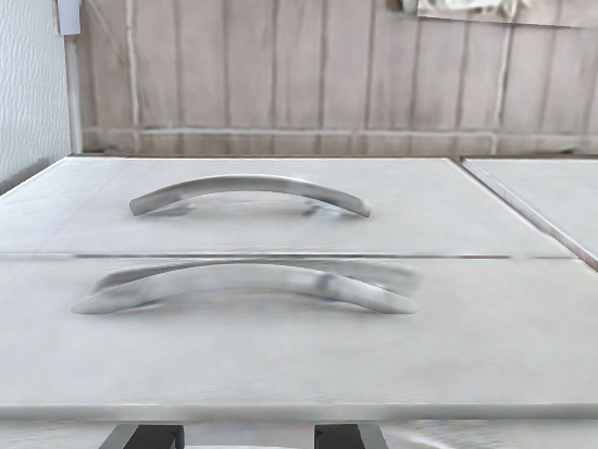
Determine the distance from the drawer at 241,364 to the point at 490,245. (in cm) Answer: 19.8 cm
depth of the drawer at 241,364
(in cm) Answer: 24.2 cm
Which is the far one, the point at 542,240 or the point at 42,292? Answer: the point at 542,240
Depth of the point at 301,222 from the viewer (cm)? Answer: 40.9 cm
